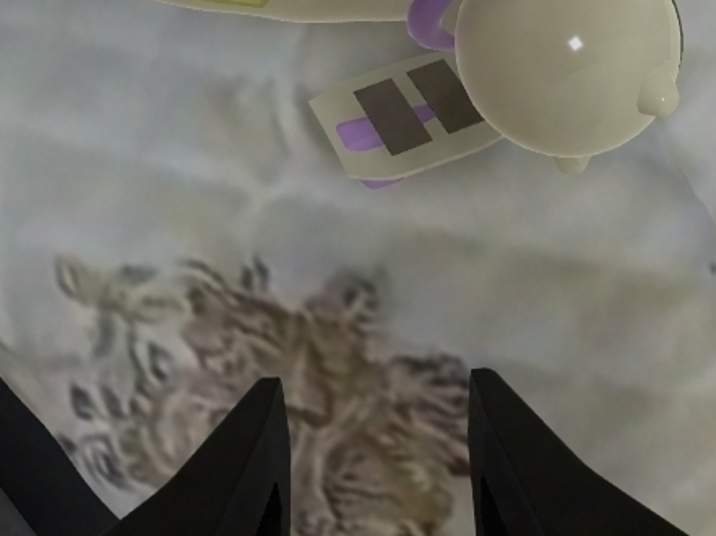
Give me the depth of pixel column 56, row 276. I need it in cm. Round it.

Depth: 21 centimetres.

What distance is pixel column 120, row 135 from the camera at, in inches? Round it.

8 inches, roughly.

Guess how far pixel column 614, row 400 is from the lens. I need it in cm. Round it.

The depth is 22 centimetres.

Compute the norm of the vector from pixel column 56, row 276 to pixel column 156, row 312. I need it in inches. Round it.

1 inch or so.

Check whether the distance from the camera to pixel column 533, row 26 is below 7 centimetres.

no

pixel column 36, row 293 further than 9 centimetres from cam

yes

